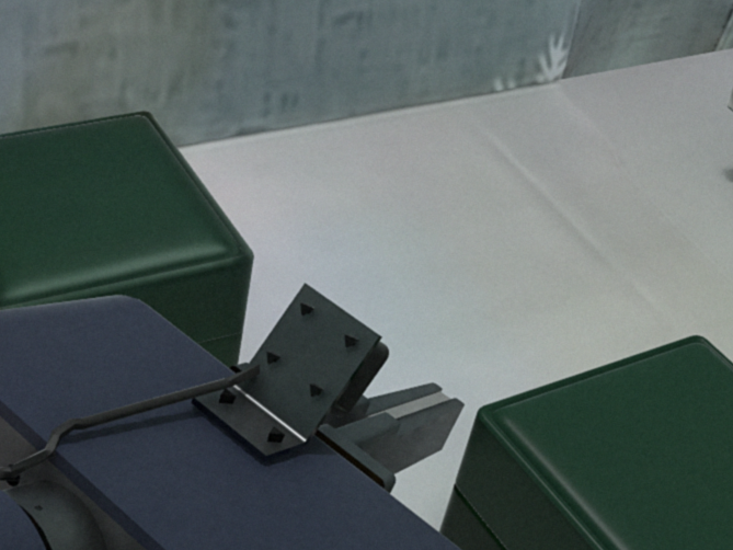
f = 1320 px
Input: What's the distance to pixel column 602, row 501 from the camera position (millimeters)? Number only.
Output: 416
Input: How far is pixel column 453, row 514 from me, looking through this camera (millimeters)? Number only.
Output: 468
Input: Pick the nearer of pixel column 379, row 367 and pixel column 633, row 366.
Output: pixel column 379, row 367
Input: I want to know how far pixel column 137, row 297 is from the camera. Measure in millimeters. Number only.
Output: 467
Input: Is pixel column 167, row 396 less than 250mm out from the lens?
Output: No
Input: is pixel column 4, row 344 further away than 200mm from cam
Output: Yes
